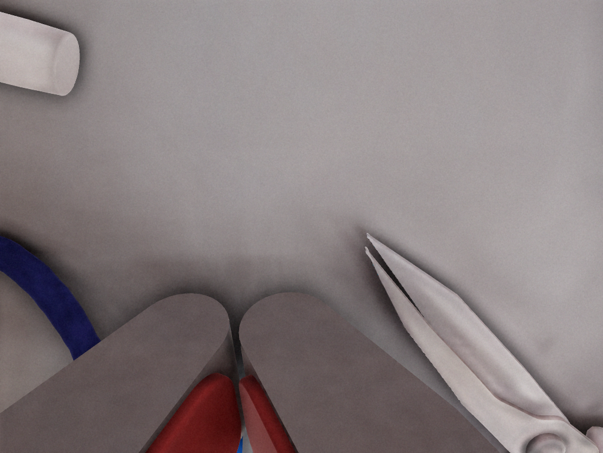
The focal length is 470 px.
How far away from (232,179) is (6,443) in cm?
6.2

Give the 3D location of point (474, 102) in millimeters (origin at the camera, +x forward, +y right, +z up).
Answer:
(99, 36, 26)

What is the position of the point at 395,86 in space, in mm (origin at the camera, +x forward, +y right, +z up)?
(98, 19, 29)

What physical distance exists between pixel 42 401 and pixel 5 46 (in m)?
0.061

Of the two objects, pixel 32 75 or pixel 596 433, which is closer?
pixel 32 75

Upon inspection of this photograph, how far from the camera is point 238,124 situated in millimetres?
100

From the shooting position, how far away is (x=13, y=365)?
12.1 centimetres

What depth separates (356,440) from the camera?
7.3cm

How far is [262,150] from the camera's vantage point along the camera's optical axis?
0.335ft

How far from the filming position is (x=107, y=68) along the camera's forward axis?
9.6 cm

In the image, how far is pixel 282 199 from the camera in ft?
0.348

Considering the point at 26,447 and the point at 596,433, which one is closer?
the point at 26,447

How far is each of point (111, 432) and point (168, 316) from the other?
0.081 feet

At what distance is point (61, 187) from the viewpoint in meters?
0.105

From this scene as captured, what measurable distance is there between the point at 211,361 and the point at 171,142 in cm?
4.7

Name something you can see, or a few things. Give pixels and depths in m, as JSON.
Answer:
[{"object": "scissors", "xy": [500, 407], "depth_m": 0.115}, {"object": "dark blue pipe cleaner", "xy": [45, 279], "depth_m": 0.104}, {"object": "white rod", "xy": [20, 58], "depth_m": 0.083}]

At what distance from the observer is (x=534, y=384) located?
4.53 inches

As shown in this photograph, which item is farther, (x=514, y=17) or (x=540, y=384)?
(x=540, y=384)
